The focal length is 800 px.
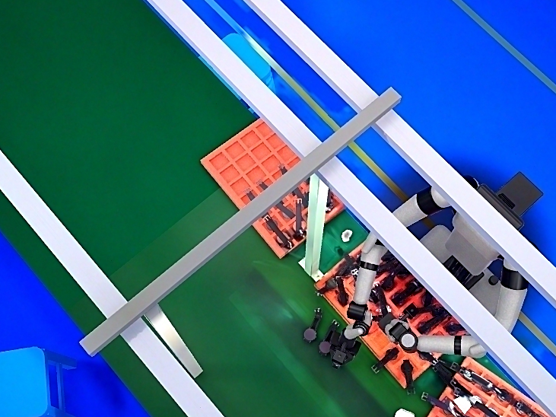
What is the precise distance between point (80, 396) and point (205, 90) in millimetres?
1474

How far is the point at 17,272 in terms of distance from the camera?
12.457ft

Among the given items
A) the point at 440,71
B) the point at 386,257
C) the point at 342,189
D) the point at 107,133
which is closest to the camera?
the point at 342,189

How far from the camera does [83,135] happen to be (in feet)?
10.586

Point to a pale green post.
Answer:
(316, 209)

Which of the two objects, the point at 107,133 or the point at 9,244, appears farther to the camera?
the point at 9,244

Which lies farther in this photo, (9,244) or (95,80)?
(9,244)

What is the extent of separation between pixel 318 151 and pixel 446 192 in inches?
13.21

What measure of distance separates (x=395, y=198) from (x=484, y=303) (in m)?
0.697

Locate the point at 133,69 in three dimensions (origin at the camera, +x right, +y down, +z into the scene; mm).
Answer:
(-596, -573, 3326)

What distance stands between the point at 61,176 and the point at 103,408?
1.091 metres

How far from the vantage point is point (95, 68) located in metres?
3.330

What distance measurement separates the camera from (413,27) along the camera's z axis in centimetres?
422.3

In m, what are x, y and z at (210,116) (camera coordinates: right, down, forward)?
(-0.273, -0.371, 3.249)

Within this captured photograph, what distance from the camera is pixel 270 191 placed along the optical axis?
1.957 m

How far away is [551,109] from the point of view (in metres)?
4.051

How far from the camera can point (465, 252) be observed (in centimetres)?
281.2

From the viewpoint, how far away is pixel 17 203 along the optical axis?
1.987 meters
